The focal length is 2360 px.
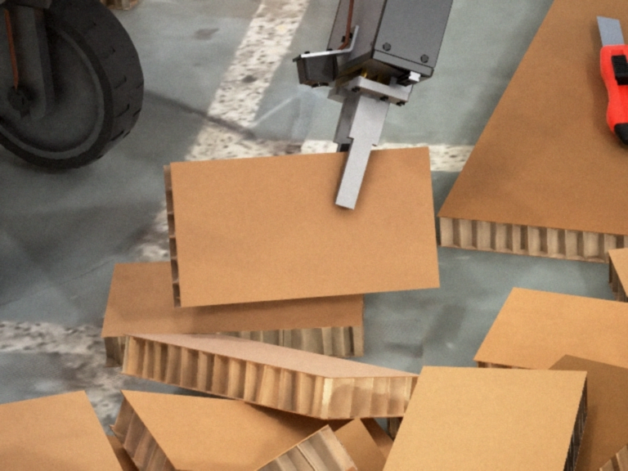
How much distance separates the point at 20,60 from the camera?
1.82 metres

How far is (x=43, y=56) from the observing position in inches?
71.40

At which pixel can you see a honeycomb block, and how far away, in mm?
(320,391), 1447 mm

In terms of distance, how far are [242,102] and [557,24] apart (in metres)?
0.28

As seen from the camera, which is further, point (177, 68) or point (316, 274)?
point (177, 68)

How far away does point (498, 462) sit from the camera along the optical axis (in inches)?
49.50

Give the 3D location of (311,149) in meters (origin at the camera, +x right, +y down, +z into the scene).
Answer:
(-0.002, -0.070, 1.906)

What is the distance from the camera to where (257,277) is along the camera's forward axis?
5.198ft

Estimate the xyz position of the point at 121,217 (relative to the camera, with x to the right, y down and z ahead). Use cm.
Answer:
(-14.9, -1.4, 183.0)

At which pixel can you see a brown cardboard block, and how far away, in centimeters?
[230, 256], 158.1 centimeters

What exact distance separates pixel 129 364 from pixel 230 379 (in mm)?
90

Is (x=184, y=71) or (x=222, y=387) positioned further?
(x=184, y=71)

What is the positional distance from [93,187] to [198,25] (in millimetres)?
301

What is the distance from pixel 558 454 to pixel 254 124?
2.432ft

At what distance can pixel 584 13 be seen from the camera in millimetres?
2031

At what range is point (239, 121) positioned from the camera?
1957mm

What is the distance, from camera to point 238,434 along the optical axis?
143.9cm

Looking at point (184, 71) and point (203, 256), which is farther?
point (184, 71)

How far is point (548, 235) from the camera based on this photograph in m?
1.72
